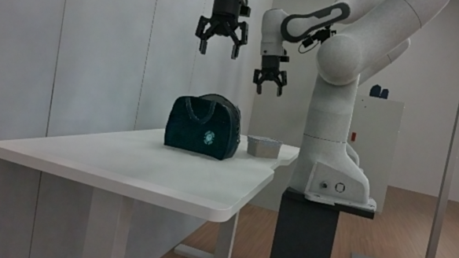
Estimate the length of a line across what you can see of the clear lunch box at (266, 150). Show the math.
Real size ~ 12.3 cm
Opposite edges: (246, 148), (278, 152)
Size in pixels = sqrt((278 - 246)**2 + (152 - 148)**2) = 32 px
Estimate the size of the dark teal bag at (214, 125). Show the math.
Real size ~ 24.5 cm
Opposite edges: (169, 113), (240, 133)
Size in pixels = sqrt((240 - 169)**2 + (133 - 113)**2) = 74 px
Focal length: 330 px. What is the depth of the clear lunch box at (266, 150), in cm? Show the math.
Distance from the camera = focal length * real size / size in pixels = 330 * 12.3 / 32 = 126.8 cm
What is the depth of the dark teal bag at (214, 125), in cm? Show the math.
Distance from the camera = focal length * real size / size in pixels = 330 * 24.5 / 74 = 109.3 cm
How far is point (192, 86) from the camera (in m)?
1.70
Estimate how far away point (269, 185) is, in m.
2.85
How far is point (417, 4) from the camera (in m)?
0.74
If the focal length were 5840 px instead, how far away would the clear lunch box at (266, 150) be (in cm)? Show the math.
Distance from the camera = focal length * real size / size in pixels = 5840 * 12.3 / 32 = 2244.8 cm
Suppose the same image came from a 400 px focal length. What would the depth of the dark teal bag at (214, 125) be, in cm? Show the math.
Distance from the camera = focal length * real size / size in pixels = 400 * 24.5 / 74 = 132.4 cm
